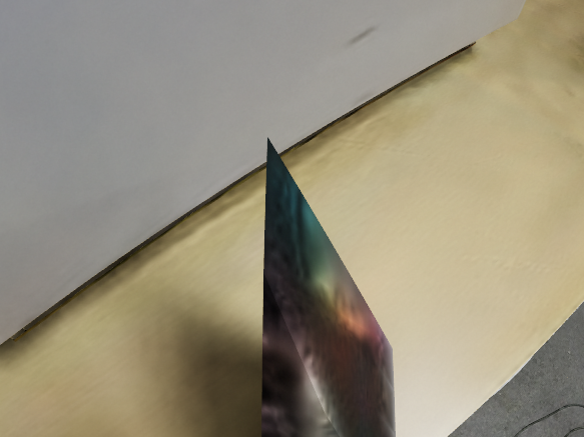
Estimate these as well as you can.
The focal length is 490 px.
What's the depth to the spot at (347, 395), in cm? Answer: 12.3 cm.
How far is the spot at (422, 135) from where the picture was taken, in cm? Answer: 30.8 cm.
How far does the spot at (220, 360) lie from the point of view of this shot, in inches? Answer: 9.3 in.
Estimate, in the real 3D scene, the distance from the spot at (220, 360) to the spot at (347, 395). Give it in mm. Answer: 125 mm.
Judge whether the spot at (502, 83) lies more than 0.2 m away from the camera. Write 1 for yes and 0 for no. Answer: 1
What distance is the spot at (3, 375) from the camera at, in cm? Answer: 22.5 cm.
